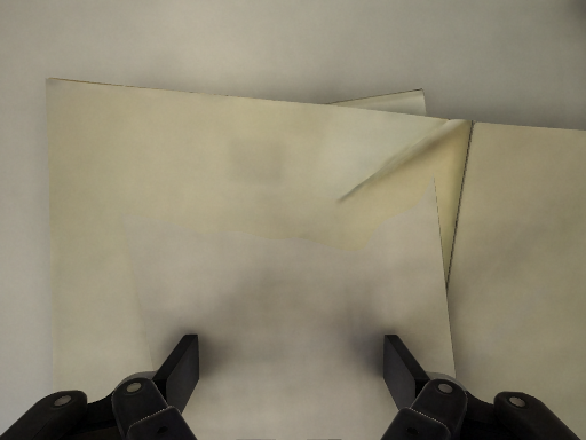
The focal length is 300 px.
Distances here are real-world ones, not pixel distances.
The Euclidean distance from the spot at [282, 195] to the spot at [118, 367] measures 11 cm.
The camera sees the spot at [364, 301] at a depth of 14 cm.
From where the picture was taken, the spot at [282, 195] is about 13 cm away.
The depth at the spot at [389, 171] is 13 cm.
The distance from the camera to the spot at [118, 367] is 14 cm.
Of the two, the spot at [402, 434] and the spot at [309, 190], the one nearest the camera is the spot at [402, 434].
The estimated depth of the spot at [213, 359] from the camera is 14 cm.
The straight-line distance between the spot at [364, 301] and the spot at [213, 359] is 8 cm.
